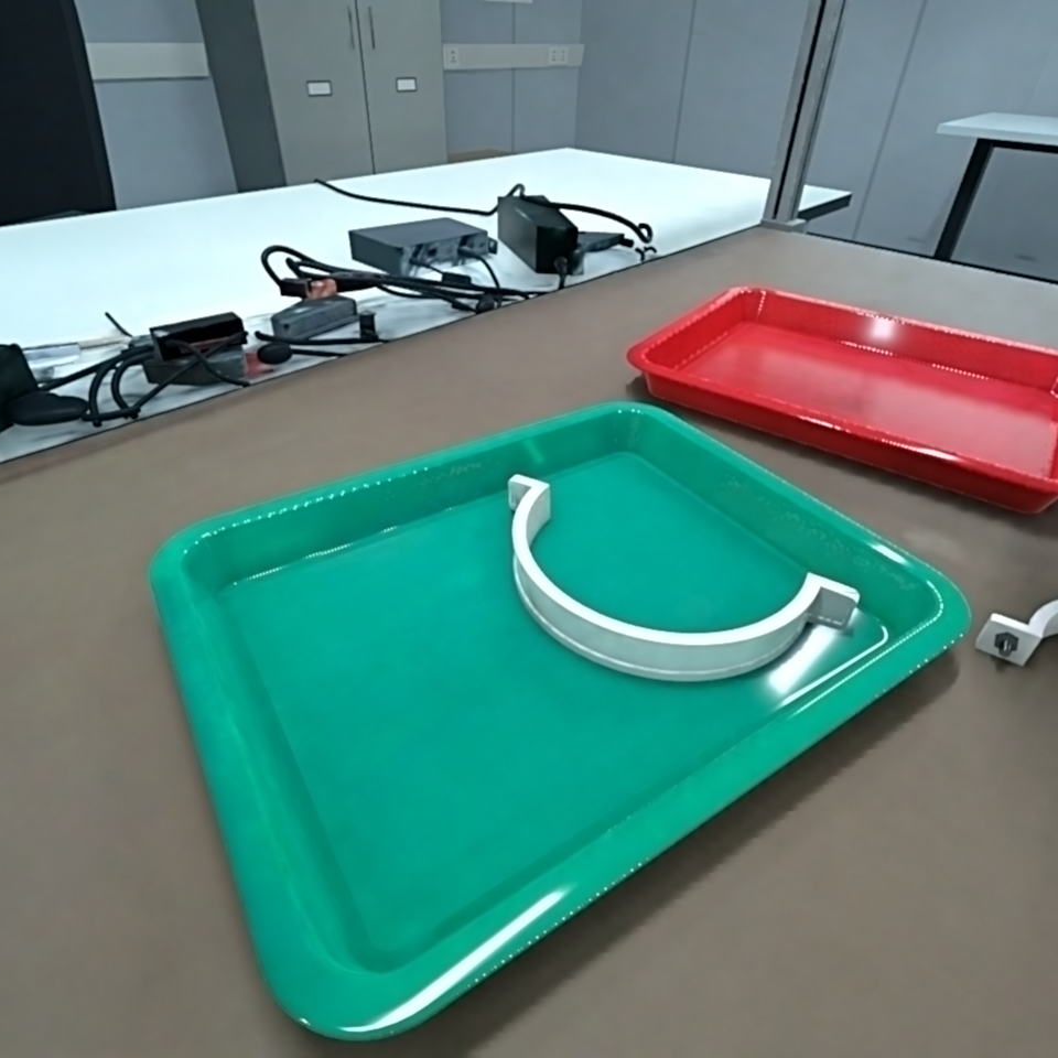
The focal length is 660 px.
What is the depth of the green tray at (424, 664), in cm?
28.6
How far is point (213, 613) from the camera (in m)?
0.323
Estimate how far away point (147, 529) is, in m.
0.397
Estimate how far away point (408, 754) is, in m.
0.275
